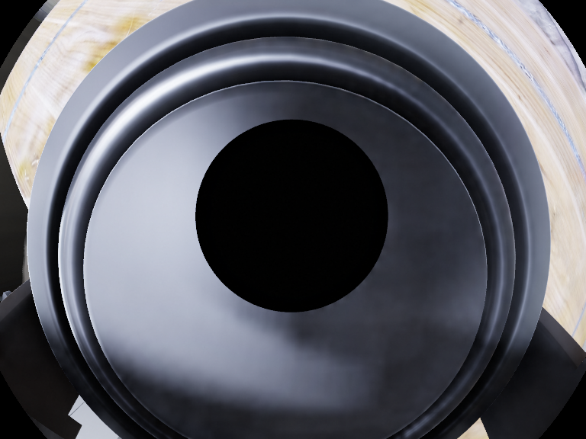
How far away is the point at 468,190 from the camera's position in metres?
0.02

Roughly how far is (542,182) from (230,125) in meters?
0.04

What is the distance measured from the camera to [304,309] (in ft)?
0.06

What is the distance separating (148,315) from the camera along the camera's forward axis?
0.02 metres

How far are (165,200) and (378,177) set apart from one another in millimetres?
18

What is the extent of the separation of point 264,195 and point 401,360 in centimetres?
2.0

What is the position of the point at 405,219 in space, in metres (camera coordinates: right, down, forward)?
(0.009, 0.000, 0.016)

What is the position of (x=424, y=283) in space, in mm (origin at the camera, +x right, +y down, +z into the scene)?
(11, 5, 17)

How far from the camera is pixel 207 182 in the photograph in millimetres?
19

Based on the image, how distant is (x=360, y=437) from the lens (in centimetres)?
1.7

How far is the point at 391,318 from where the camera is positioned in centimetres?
1.7

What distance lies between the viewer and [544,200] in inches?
0.60

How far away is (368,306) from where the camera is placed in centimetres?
1.7

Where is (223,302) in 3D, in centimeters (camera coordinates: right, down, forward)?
(-0.5, 0.7, 1.6)

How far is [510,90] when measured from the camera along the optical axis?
12.8cm

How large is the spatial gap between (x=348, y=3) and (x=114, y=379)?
1.96 inches

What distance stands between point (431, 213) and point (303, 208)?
1.1cm
